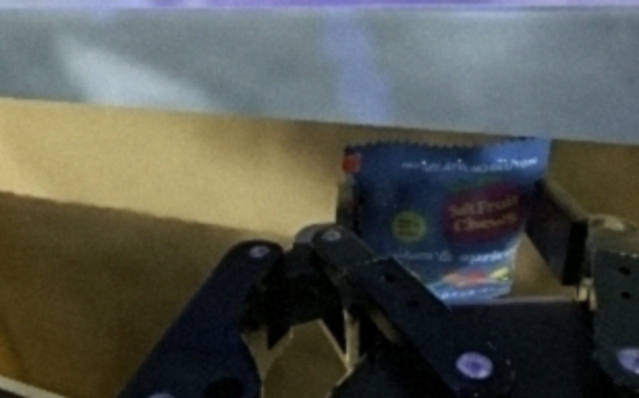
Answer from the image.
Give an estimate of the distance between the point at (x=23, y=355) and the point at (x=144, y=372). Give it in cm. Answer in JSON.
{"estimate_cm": 46.4}

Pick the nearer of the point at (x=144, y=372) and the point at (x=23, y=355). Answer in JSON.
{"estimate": "point at (x=144, y=372)"}

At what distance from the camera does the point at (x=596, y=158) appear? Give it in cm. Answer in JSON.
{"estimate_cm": 18.3}

